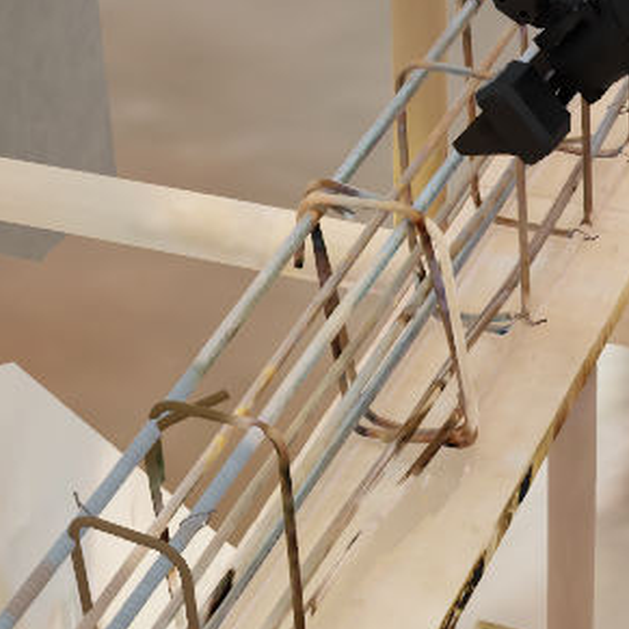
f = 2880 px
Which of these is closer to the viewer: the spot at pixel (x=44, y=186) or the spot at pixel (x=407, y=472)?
The spot at pixel (x=407, y=472)
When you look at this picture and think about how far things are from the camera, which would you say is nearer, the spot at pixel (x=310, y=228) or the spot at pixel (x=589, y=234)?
The spot at pixel (x=310, y=228)
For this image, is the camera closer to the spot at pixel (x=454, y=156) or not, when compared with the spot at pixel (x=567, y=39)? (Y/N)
N
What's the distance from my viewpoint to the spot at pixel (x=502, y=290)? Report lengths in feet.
Roughly 8 feet
